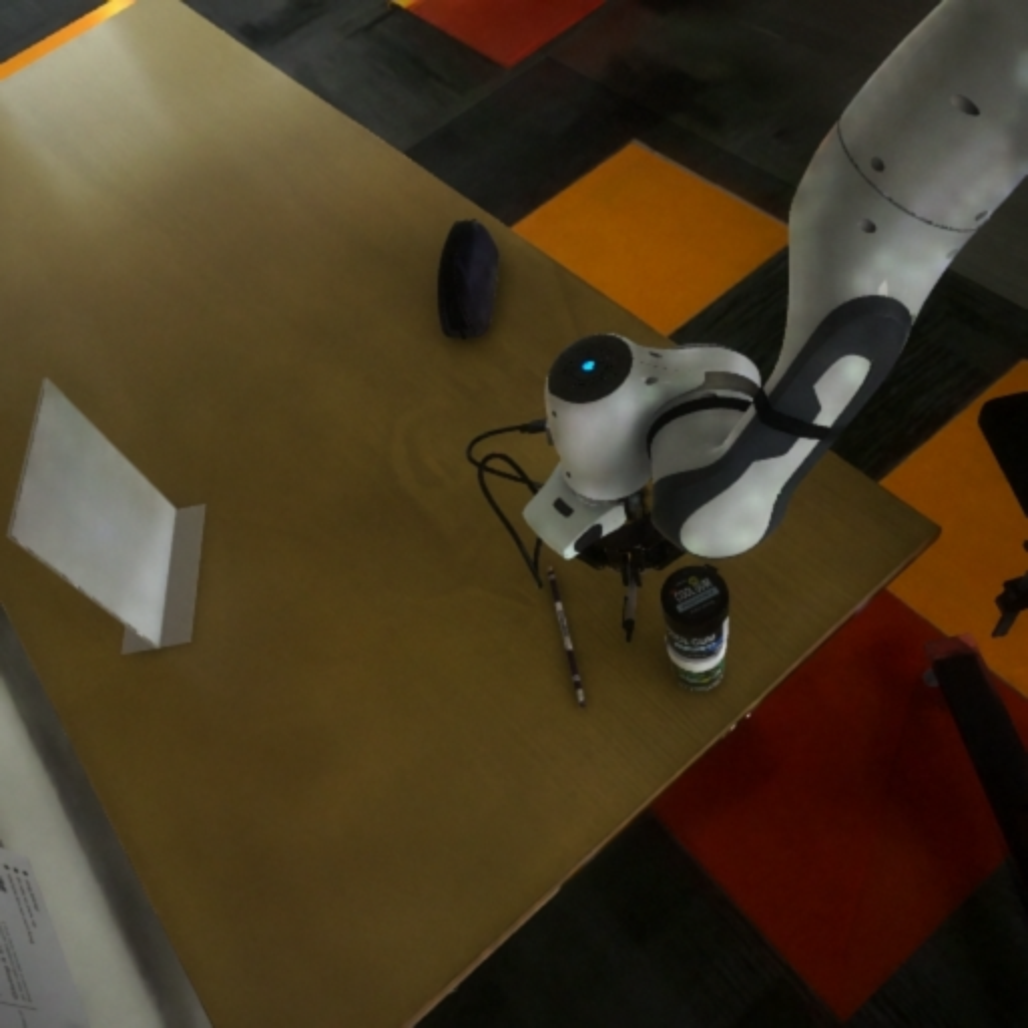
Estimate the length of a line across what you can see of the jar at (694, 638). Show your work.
Physical size ~ 5.5 cm
Endpoints: (669, 640), (726, 636)
Size in pixels = sqrt((726 - 669)**2 + (640 - 636)**2) = 57 px
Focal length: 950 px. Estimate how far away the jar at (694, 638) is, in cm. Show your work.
Depth = focal length * physical size / size in pixels = 950 * 5.5 / 57 = 91.7 cm
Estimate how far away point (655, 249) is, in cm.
242.7
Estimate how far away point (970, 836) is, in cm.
155.9
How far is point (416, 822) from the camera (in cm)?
99.1
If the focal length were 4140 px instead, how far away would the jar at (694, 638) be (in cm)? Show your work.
Depth = focal length * physical size / size in pixels = 4140 * 5.5 / 57 = 399.5 cm
